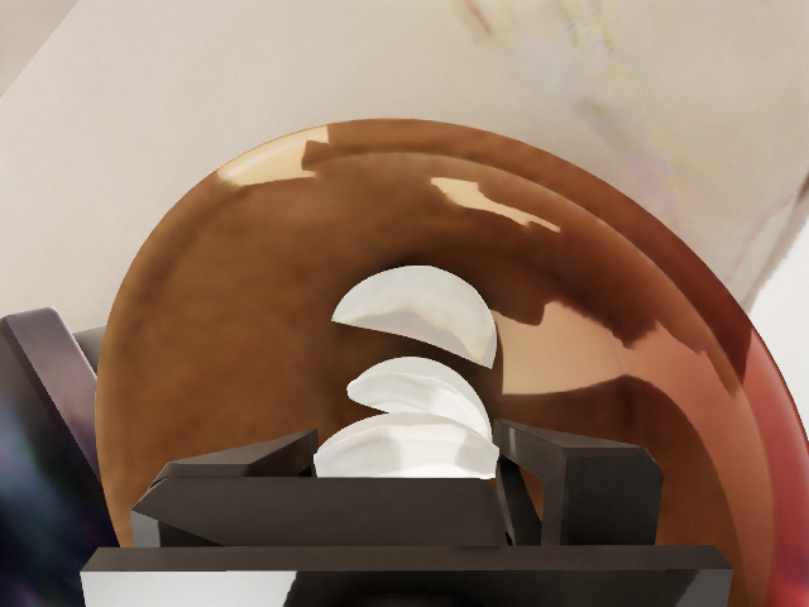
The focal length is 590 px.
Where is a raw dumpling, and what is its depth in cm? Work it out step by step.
Position in the image: (430, 304)
Endpoints: (355, 285), (495, 327)
Size in pixels = sqrt((495 - 355)^2 + (327 - 285)^2) = 146 px
True size ≈ 5.7 cm
Depth = focal length * true size / size in pixels = 590 * 5.7 / 146 = 23.0 cm
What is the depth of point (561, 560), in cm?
9.5
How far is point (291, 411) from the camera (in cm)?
25.9
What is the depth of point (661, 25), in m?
0.20
